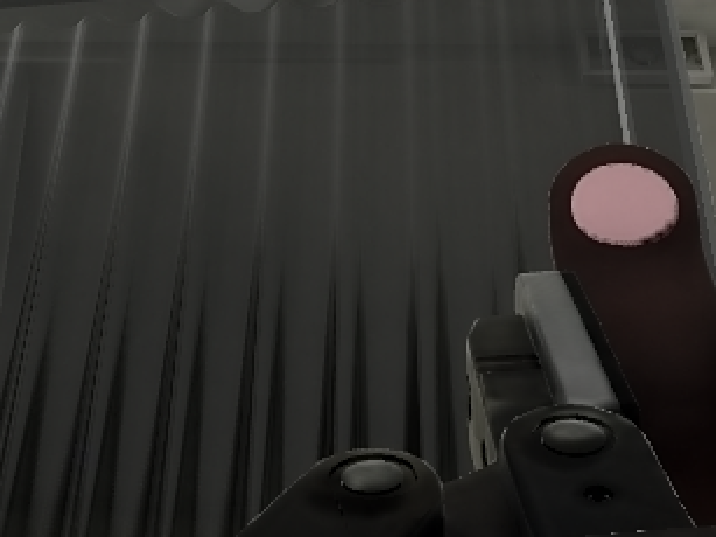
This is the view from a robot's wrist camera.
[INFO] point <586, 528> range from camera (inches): 4.3
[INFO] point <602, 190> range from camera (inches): 7.7
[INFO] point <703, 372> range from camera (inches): 6.6
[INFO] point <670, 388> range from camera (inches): 6.5
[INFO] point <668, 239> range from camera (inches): 7.5
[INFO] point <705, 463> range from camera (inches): 6.3
